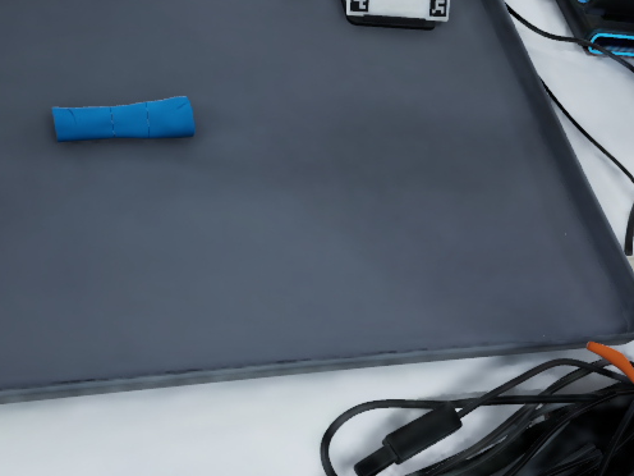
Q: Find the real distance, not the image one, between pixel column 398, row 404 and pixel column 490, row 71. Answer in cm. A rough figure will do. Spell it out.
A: forty-one centimetres
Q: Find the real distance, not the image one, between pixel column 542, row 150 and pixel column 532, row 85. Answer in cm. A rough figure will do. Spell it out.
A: eight centimetres
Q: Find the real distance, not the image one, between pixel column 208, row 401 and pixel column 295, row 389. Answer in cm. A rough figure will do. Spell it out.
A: six centimetres
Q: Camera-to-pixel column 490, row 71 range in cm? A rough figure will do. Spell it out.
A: seventy centimetres
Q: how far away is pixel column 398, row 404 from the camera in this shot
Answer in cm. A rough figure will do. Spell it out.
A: forty-six centimetres
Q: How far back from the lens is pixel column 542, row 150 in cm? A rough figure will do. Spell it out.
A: sixty-five centimetres
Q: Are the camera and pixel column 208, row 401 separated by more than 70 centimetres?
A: no
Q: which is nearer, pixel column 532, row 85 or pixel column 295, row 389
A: pixel column 295, row 389
